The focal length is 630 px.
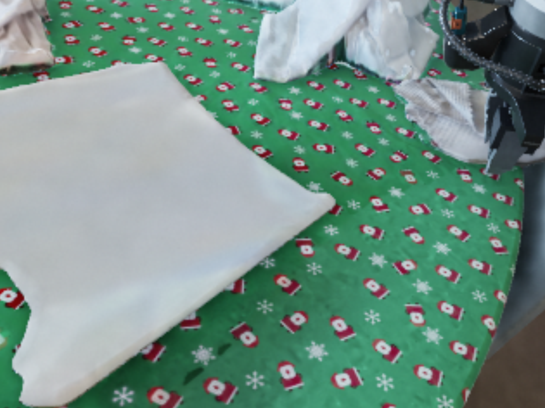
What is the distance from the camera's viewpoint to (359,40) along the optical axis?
71.3cm

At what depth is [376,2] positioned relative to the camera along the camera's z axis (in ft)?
2.371

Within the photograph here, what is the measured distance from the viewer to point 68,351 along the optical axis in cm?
39.9

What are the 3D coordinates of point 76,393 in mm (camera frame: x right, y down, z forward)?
(-114, 110, 383)

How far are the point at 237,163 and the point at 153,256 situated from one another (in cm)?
13.3

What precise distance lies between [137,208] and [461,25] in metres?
0.301

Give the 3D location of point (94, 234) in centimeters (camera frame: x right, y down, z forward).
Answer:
(-13.0, 2.2, 47.4)

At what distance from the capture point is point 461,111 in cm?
68.9

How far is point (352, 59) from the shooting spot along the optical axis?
735 millimetres

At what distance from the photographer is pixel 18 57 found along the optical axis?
2.020 feet

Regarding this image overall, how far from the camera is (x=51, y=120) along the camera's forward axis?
56.8 centimetres

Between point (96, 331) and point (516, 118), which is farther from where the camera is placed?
point (516, 118)

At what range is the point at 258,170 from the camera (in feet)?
1.832

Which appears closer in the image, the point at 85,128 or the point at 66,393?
the point at 66,393

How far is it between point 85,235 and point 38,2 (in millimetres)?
351

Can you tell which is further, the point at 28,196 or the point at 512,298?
the point at 512,298

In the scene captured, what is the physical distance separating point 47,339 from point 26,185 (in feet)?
0.486
